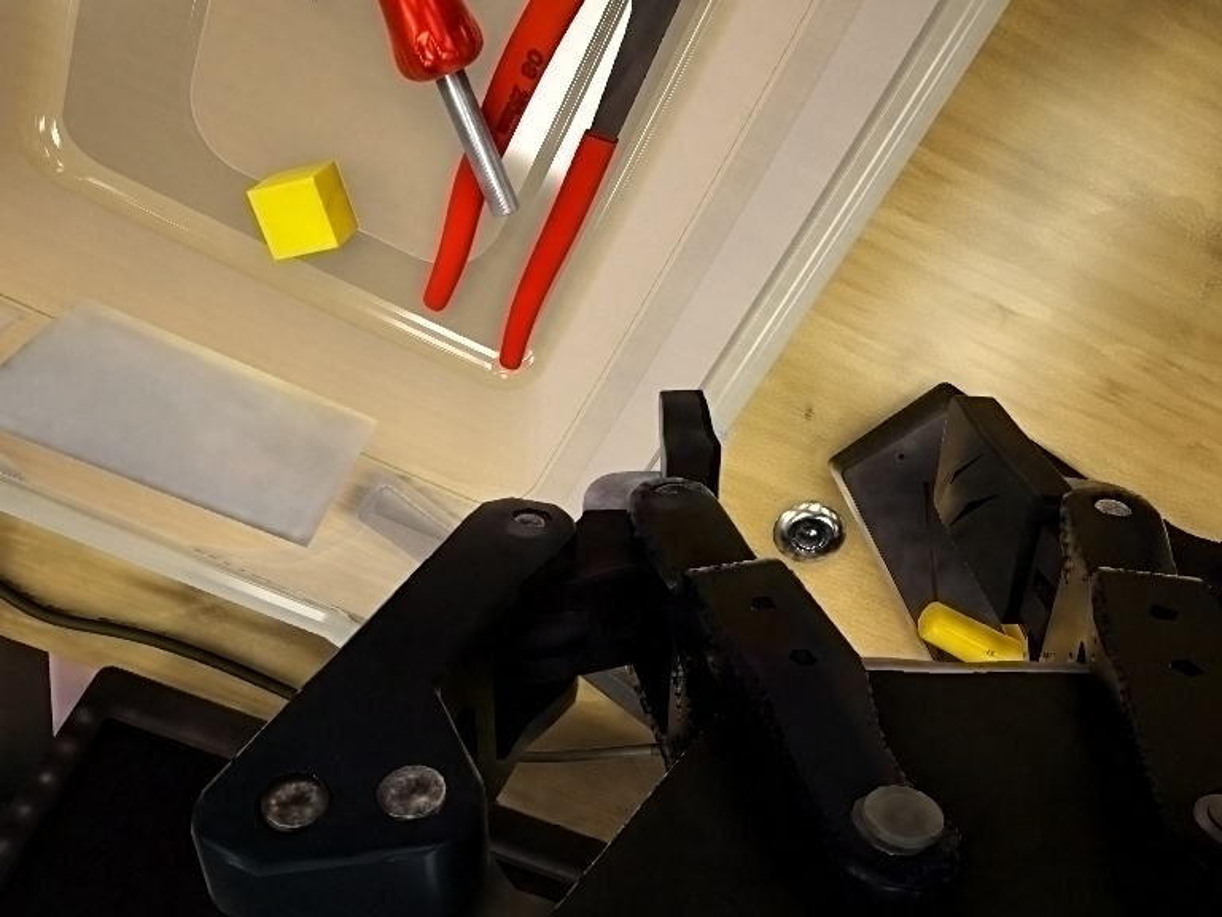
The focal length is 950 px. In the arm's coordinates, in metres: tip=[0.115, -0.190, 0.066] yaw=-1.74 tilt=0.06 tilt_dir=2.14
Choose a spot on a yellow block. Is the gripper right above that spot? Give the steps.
Yellow block: pixel (309, 222)
Where the gripper would land: (789, 314)
Error right in the picture ≈ -0.155 m
Error up in the picture ≈ -0.013 m (measured parallel to the ground, though from here the point appears above the landing spot)
Picture right, in the arm's axes = (cos(yaw), sin(yaw)) = (cos(-1.74), sin(-1.74)) = (-0.168, -0.986)
Picture up, in the arm's axes = (-sin(yaw), cos(yaw)) = (0.986, -0.168)
Move = error right × picture right + error up × picture up = -0.155 × (-0.168, -0.986) + (-0.013) × (0.986, -0.168) = (0.013, 0.155) m
New position = tip + move = (0.115, -0.190) + (0.013, 0.155) = (0.128, -0.035) m
Distance to move = √(0.013² + 0.155²) = 0.156 m
Lined up (within 0.02 m)? 0.156 ≥ 0.02, so no
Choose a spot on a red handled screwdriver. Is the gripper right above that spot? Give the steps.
Red handled screwdriver: pixel (446, 48)
Where the gripper would land: (789, 314)
Error right in the picture ≈ -0.100 m
Error up in the picture ≈ 0.044 m
Picture right, in the arm's axes = (cos(yaw), sin(yaw)) = (cos(-1.74), sin(-1.74)) = (-0.168, -0.986)
Picture up, in the arm's axes = (-sin(yaw), cos(yaw)) = (0.986, -0.168)
Move = error right × picture right + error up × picture up = -0.100 × (-0.168, -0.986) + 0.044 × (0.986, -0.168) = (0.060, 0.091) m
New position = tip + move = (0.115, -0.190) + (0.060, 0.091) = (0.175, -0.099) m
Distance to move = √(0.060² + 0.091²) = 0.109 m
Lined up (within 0.02 m)? 0.109 ≥ 0.02, so no
